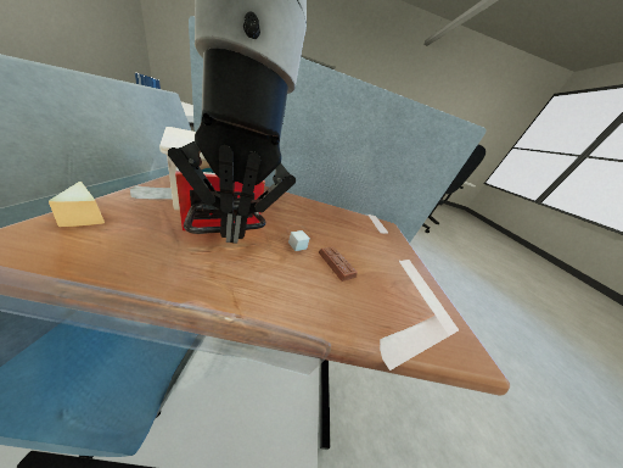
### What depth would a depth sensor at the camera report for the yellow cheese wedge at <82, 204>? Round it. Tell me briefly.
Around 21 centimeters.

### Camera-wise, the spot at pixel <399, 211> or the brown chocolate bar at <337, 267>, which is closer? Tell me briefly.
The brown chocolate bar at <337, 267>, it seems.

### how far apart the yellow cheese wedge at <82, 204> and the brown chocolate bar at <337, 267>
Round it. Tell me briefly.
33 centimeters or so.

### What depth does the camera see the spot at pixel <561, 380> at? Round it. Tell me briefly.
Close to 106 centimeters.

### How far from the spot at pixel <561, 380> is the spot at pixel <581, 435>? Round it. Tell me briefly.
Around 33 centimeters.

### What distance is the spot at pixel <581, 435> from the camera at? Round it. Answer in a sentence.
Its depth is about 84 centimeters.

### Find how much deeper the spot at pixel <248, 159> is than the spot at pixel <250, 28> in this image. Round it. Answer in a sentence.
It's 6 centimeters farther away.

